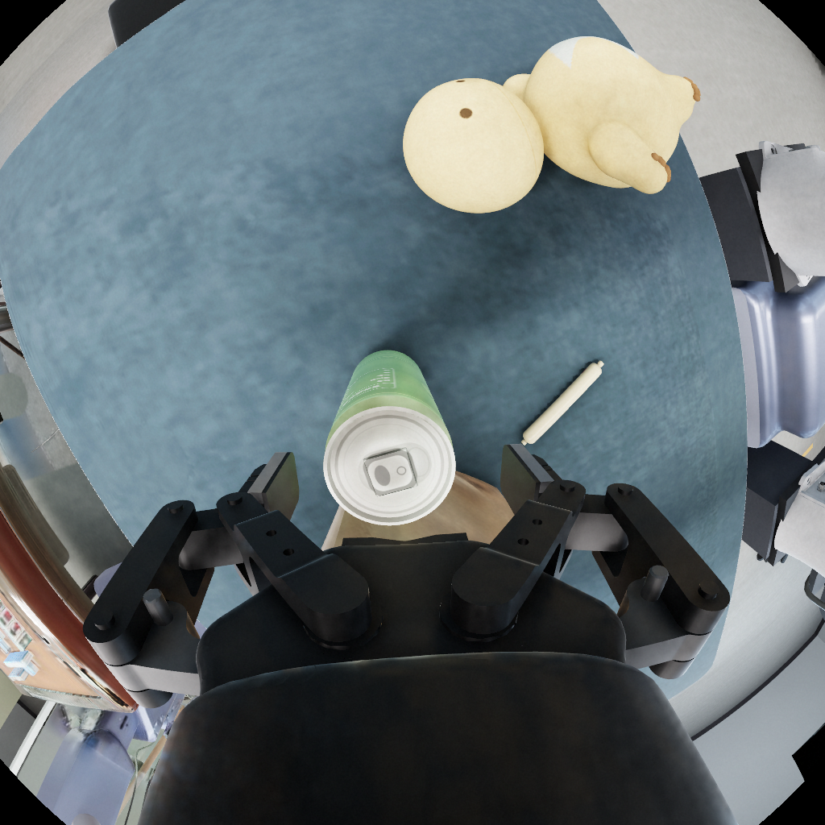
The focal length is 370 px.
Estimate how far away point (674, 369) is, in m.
0.30
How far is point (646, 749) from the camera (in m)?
0.02
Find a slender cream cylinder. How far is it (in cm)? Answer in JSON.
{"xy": [555, 408], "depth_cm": 28.7}
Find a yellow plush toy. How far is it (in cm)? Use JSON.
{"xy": [584, 101], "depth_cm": 14.3}
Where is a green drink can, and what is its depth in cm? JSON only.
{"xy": [401, 418], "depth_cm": 14.3}
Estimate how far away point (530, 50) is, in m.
0.20
